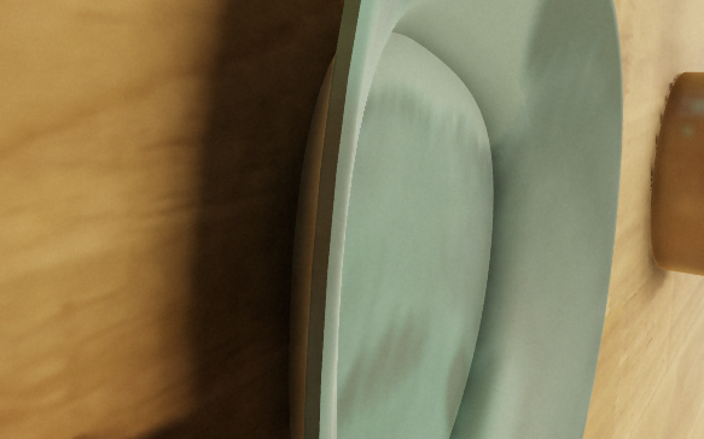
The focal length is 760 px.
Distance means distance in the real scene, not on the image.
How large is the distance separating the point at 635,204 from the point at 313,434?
25.8 centimetres

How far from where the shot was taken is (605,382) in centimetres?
30.6

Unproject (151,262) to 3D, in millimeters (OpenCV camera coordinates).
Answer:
(-24, 5, 90)

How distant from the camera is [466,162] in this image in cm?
15.8

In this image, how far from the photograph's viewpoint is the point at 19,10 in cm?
7.0

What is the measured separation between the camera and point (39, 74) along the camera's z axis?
0.239 feet

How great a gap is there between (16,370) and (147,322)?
18 millimetres

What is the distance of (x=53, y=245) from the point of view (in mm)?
77

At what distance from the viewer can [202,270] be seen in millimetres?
98

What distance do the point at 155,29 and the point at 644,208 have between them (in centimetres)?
28.0

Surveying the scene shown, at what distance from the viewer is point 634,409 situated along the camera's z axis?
36.2 cm

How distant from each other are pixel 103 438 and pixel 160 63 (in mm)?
44

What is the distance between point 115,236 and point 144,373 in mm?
18

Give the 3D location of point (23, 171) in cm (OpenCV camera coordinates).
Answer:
(-3.3, -0.5, 7.3)

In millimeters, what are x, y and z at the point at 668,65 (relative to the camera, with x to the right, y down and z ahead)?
(131, -65, 334)

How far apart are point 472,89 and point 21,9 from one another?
0.101m

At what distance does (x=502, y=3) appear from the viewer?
5.32 inches

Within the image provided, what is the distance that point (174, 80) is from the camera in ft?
0.292
